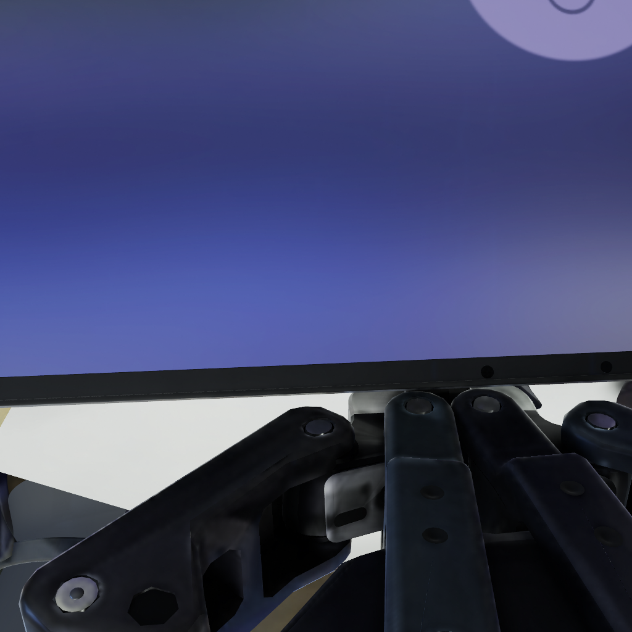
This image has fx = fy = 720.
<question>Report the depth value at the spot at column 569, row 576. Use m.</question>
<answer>0.087 meters</answer>
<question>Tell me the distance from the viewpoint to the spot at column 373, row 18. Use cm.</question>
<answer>13.8 centimeters</answer>
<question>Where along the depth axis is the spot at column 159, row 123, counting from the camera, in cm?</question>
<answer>13.4 centimeters</answer>
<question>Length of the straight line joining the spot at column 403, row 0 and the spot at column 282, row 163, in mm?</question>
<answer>40 millimeters</answer>
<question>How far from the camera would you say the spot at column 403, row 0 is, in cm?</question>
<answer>13.9 centimeters</answer>
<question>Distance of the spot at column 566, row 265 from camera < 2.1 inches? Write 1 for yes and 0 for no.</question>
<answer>0</answer>
